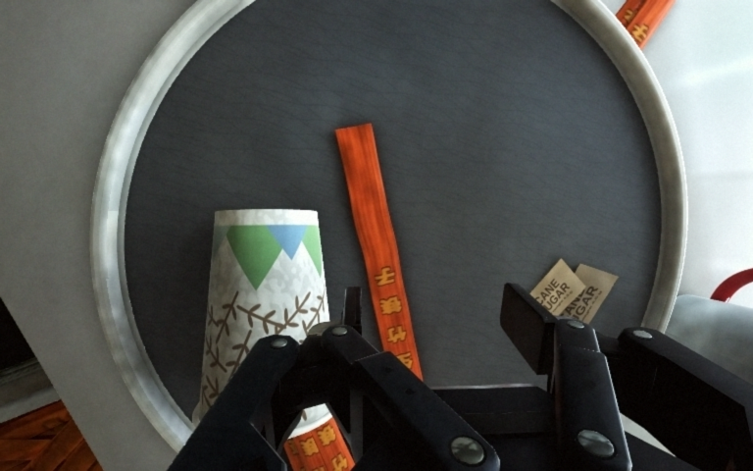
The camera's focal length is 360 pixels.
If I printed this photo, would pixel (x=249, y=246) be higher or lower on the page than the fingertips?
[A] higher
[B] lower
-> [A] higher
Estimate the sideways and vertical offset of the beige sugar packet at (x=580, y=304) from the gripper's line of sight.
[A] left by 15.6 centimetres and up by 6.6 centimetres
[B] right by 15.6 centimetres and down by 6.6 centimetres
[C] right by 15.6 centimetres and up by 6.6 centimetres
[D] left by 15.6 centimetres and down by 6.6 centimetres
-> [B] right by 15.6 centimetres and down by 6.6 centimetres
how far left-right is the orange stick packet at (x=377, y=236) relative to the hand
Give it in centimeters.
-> Left by 1.9 centimetres.
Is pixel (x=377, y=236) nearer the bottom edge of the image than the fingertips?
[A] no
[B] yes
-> [A] no
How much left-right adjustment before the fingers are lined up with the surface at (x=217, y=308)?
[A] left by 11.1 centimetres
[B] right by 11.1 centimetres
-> [A] left by 11.1 centimetres
